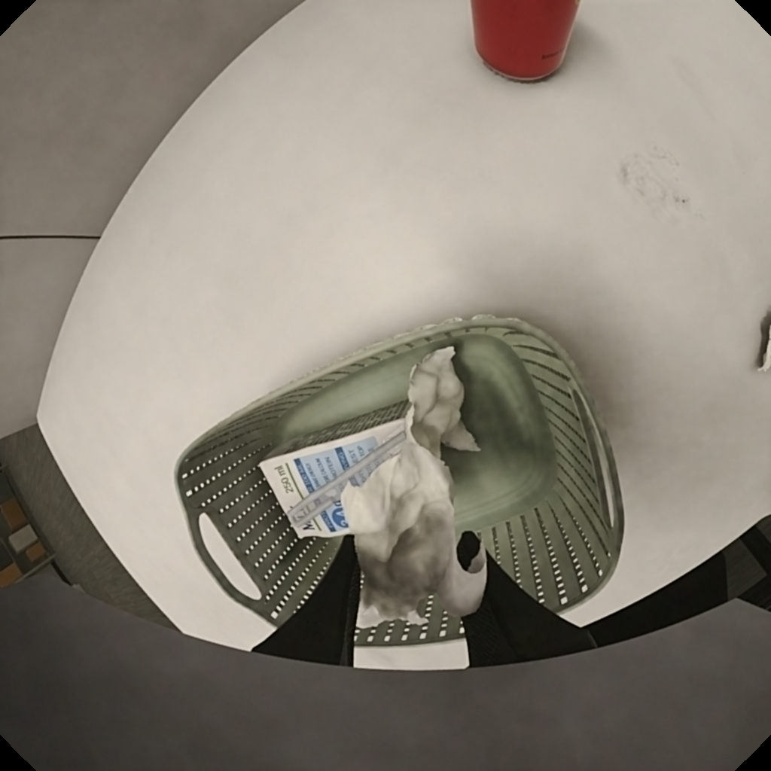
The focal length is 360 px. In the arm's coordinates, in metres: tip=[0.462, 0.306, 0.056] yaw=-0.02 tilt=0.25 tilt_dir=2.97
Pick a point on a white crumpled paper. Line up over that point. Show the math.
White crumpled paper: pixel (433, 426)
Where the gripper would land: (432, 468)
Error right in the image ≈ -0.001 m
Error up in the image ≈ 0.028 m
Image right, in the arm's axes = (cos(yaw), sin(yaw)) = (cos(-0.02), sin(-0.02)) = (1.000, -0.020)
Image up, in the arm's axes = (-sin(yaw), cos(yaw)) = (0.020, 1.000)
Move = error right × image right + error up × image up = -0.001 × (1.000, -0.020) + 0.028 × (0.020, 1.000) = (0.000, 0.028) m
New position = tip + move = (0.462, 0.306) + (0.000, 0.028) = (0.462, 0.334) m
Distance to move = √(0.000² + 0.028²) = 0.028 m
Lined up before the move (within 0.02 m)? 0.028 ≥ 0.02, so no
